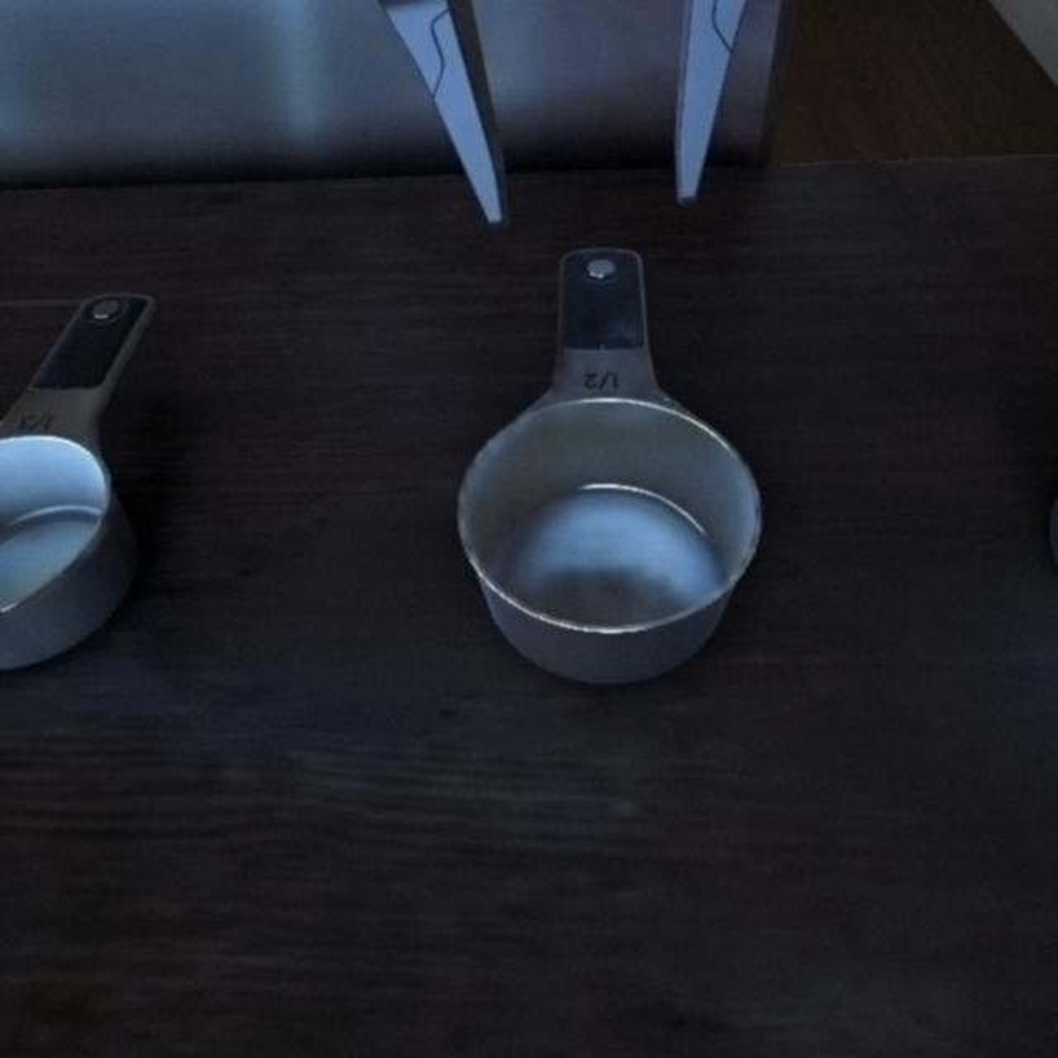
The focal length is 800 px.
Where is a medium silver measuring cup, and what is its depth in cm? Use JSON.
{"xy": [562, 551], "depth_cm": 22.7}
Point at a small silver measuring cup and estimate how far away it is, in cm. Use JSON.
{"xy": [50, 521], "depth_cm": 24.5}
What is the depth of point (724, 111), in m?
0.348
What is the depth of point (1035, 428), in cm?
24.7
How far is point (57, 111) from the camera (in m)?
0.391
